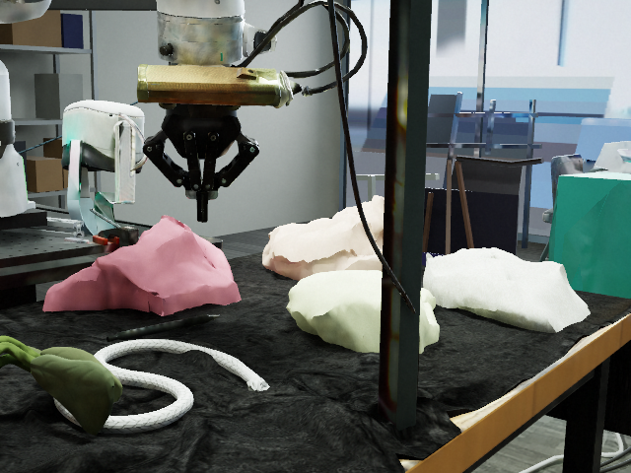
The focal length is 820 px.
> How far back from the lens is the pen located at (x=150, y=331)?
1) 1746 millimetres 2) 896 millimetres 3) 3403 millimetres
2) 896 millimetres
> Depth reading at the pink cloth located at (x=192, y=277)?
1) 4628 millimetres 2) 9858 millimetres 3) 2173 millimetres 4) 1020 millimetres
4) 1020 millimetres
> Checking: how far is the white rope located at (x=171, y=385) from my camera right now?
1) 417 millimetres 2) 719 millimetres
2) 719 millimetres
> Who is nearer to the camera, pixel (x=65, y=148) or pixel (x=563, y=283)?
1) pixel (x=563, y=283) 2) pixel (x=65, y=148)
1) pixel (x=563, y=283)
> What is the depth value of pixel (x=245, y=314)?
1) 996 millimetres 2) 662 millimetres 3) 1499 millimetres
1) 996 millimetres
